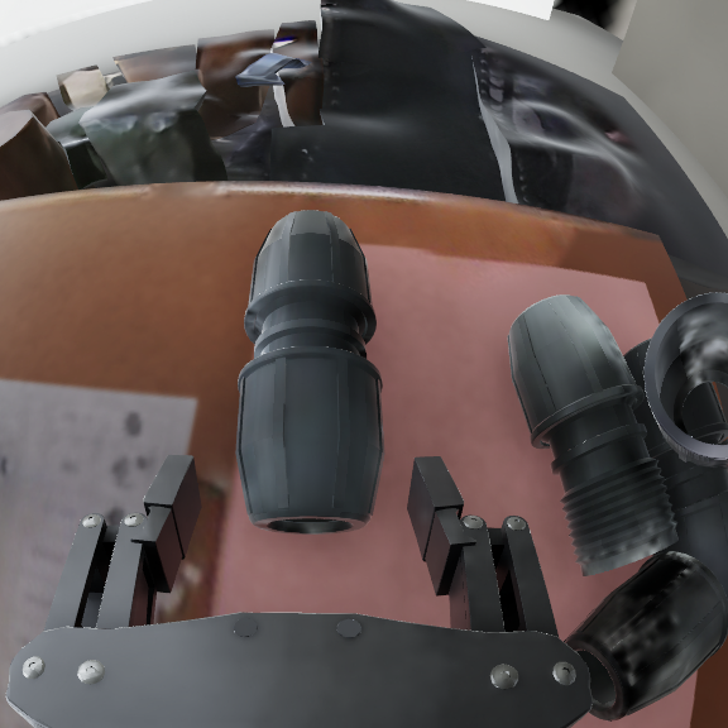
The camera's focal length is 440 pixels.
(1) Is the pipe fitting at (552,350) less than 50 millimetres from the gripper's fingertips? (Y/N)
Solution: N
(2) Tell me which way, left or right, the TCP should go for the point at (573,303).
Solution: right
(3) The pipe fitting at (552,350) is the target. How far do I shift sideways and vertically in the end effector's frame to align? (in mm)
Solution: right by 83 millimetres; up by 28 millimetres
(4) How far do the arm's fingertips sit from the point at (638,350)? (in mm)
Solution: 141 millimetres
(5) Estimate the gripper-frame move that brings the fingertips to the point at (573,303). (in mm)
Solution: right by 97 millimetres; up by 42 millimetres; forward by 45 millimetres
